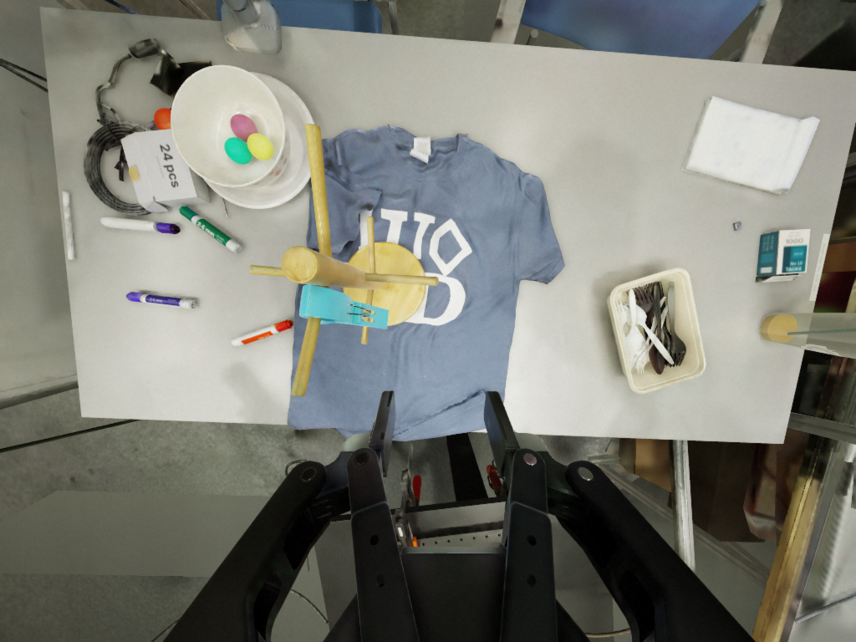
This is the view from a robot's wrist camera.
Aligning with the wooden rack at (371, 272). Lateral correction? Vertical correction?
Left 9.0 cm, up 1.7 cm
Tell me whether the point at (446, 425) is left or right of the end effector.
Right
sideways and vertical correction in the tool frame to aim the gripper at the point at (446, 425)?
Right 3.2 cm, down 31.3 cm
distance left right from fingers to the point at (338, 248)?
Left 17.2 cm
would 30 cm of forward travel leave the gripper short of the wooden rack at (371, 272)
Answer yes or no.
No
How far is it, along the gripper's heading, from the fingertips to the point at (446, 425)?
27.0 cm
